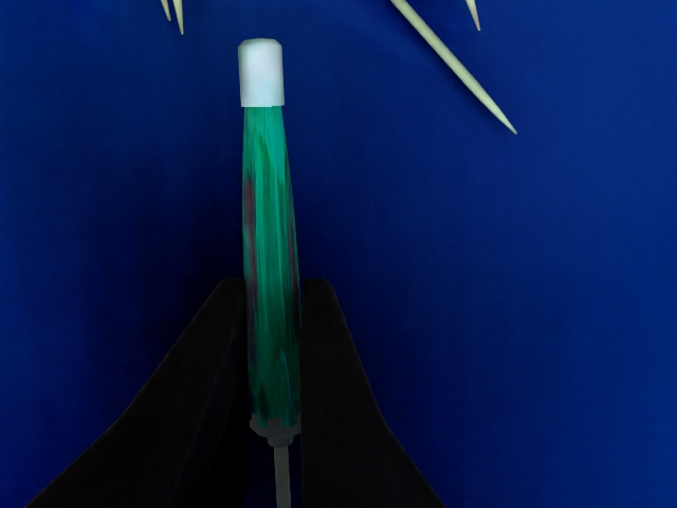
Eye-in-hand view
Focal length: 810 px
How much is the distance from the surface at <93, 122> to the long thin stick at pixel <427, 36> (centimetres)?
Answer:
7.3 cm
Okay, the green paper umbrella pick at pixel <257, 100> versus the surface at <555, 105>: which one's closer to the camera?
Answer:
the green paper umbrella pick at pixel <257, 100>
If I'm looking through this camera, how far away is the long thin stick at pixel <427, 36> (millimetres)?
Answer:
158 mm
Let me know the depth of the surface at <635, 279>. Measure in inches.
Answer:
7.0 in
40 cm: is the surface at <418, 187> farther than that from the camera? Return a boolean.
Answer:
false
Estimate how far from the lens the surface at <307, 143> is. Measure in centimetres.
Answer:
17.3 cm
